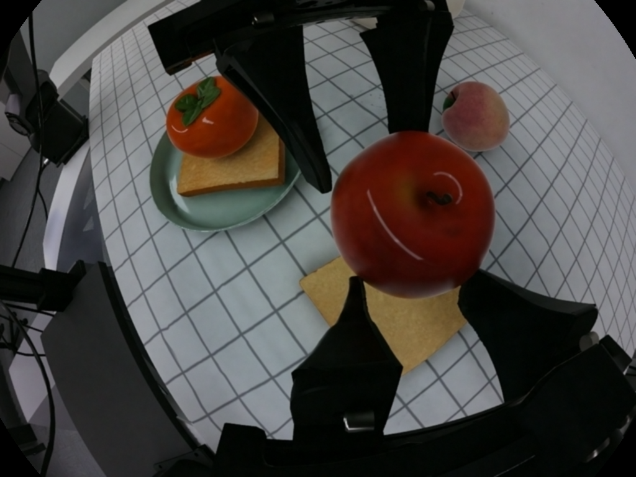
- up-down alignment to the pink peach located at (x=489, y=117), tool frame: 0.10 m up
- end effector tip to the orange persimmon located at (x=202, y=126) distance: 0.18 m
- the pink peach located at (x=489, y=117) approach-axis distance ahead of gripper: 0.11 m
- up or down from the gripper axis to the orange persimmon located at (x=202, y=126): up
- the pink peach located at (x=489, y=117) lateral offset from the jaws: 0.11 m to the right
